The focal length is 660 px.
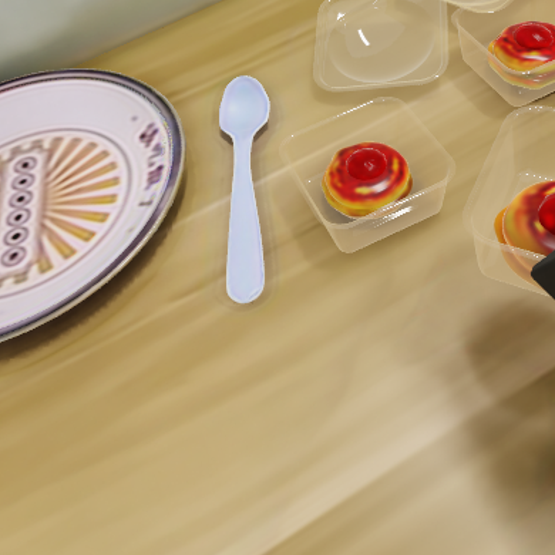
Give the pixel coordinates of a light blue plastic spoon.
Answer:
(251,104)

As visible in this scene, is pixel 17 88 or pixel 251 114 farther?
pixel 17 88

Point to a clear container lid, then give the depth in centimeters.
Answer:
(363, 49), 39.0 centimeters

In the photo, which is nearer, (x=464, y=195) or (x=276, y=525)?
(x=276, y=525)

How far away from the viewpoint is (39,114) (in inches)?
16.21

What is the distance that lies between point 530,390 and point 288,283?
11.6 cm

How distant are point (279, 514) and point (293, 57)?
27.2 cm

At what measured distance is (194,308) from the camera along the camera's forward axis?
1.029 ft

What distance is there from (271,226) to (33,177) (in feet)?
0.486

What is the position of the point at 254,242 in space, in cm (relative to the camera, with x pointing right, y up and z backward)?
(-1.1, 1.8, -32.3)

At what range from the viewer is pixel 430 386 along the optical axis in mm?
268

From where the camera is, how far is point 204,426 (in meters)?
0.280

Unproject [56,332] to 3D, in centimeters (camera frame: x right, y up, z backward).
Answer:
(-10.4, -2.5, -32.3)

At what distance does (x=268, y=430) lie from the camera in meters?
0.273

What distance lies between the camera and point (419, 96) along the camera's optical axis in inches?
14.29

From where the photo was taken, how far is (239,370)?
0.953 ft

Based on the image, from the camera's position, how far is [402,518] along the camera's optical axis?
24.3 centimetres

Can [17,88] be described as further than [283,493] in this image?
Yes

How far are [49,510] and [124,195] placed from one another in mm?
159
